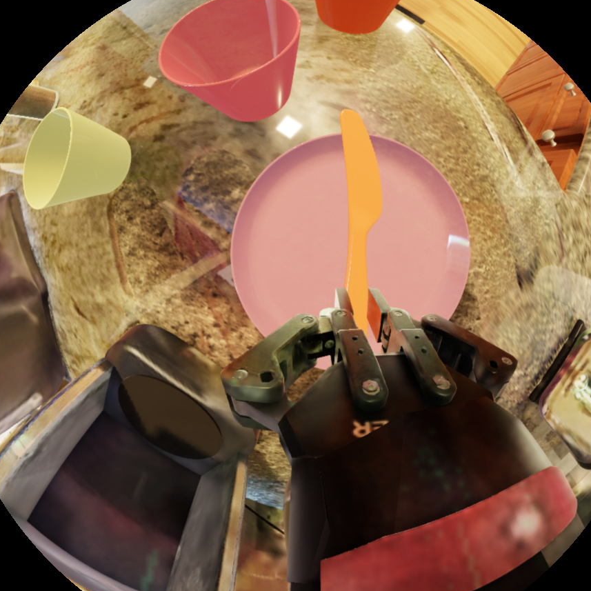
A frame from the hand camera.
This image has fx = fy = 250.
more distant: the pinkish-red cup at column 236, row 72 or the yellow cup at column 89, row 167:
the pinkish-red cup
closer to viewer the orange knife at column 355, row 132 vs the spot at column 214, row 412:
the orange knife at column 355, row 132
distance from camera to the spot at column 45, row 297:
21 centimeters
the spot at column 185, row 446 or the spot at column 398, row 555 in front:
the spot at column 398, row 555
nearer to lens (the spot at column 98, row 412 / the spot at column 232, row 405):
the spot at column 232, row 405
